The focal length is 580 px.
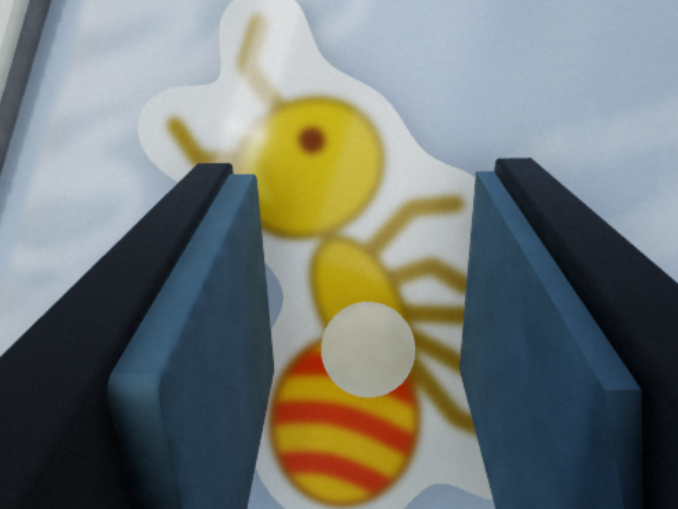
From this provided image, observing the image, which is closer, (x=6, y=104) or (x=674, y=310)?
(x=674, y=310)

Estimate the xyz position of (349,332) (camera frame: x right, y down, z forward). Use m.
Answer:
(0.001, 0.009, 0.070)

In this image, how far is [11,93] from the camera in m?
0.079

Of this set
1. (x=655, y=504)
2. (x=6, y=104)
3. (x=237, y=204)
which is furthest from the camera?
(x=6, y=104)

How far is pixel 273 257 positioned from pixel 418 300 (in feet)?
0.069

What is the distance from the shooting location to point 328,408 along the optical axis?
83mm

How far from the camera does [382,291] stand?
3.19 inches

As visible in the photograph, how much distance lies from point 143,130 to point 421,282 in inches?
1.72

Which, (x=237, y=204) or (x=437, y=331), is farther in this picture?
(x=437, y=331)

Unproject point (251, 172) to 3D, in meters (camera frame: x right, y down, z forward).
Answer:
(-0.012, -0.011, 0.080)

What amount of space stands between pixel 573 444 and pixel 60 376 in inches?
1.23

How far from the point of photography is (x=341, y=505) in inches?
3.35

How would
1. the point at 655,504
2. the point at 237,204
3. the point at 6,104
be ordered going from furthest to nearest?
the point at 6,104 → the point at 237,204 → the point at 655,504

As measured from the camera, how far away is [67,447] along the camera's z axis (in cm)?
2.9

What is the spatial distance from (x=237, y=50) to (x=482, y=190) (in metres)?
0.038

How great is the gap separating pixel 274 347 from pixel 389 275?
0.063 feet

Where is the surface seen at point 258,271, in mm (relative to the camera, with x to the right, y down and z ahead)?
(-9, 2, 67)

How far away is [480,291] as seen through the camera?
6.4 cm

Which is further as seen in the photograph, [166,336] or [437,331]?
[437,331]

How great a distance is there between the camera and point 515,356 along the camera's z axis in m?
0.050

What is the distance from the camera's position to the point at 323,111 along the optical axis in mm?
78

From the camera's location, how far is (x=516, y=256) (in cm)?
5.0
